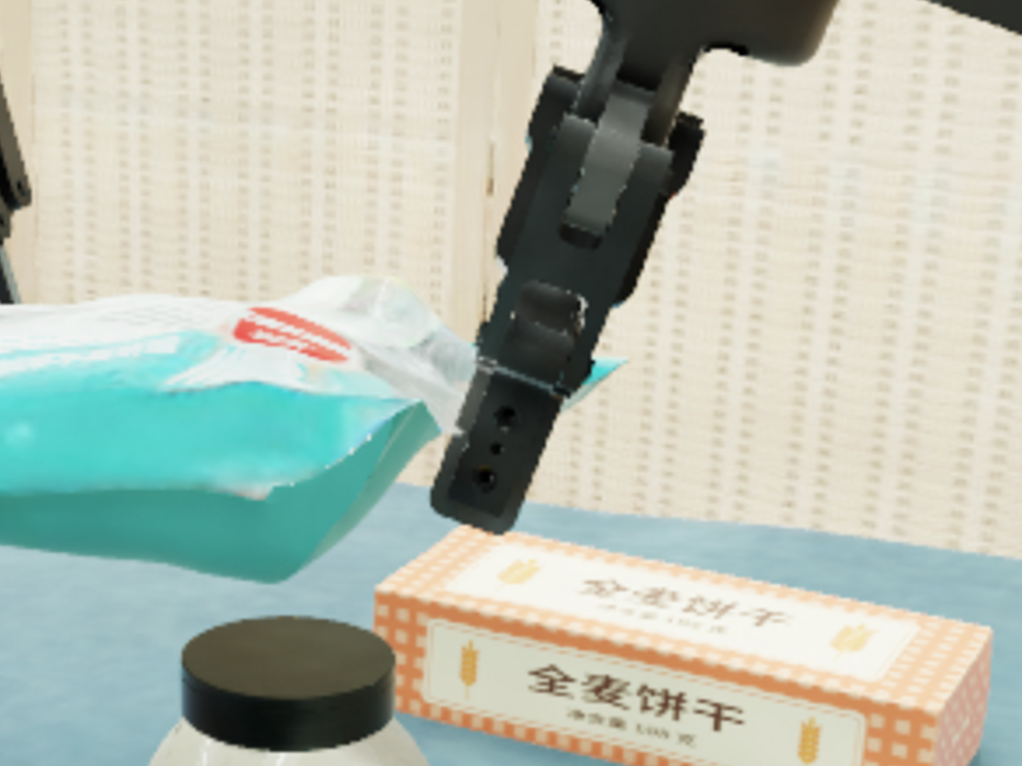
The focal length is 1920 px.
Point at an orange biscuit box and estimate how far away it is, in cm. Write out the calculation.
Position in the image: (638, 638)
Opposite edges: (375, 616), (979, 738)
Size in the image = √((979 - 375)² + (738 - 616)²) = 616 px
Actual size ≈ 23.3 cm
Depth = focal length · actual size / size in the image = 1920 · 23.3 / 616 = 72.6 cm
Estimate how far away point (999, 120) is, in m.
1.24
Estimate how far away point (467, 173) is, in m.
1.51
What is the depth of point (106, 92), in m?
1.67
